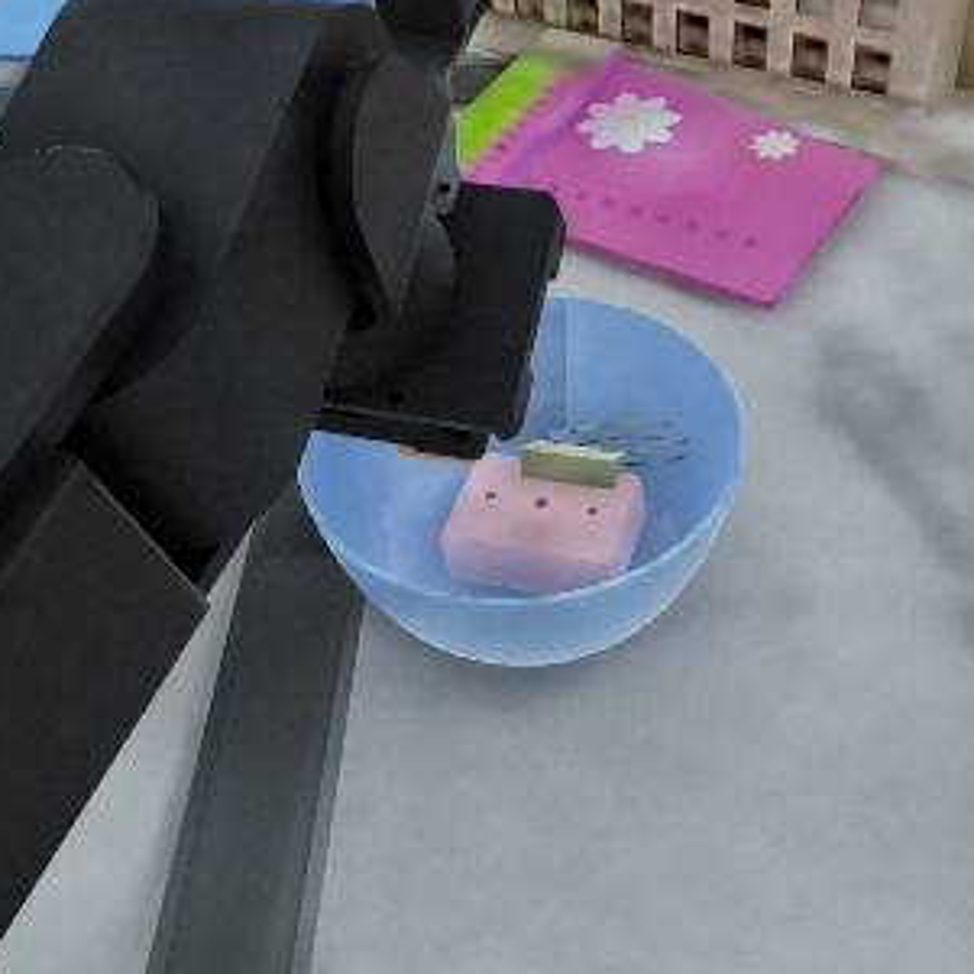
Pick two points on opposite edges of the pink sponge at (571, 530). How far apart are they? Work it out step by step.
True size ≈ 6.6 cm
Endpoints: (453, 513), (636, 540)
Apparent size = √((636 - 453)² + (540 - 513)²) = 185 px
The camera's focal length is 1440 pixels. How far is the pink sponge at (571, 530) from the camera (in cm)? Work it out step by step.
Depth = focal length × true size / apparent size = 1440 × 6.6 / 185 = 51.4 cm
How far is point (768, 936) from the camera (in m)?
0.42
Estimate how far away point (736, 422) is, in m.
0.48
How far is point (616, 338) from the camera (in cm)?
52.9
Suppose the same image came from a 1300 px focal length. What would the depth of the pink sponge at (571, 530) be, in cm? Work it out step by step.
Depth = focal length × true size / apparent size = 1300 × 6.6 / 185 = 46.4 cm
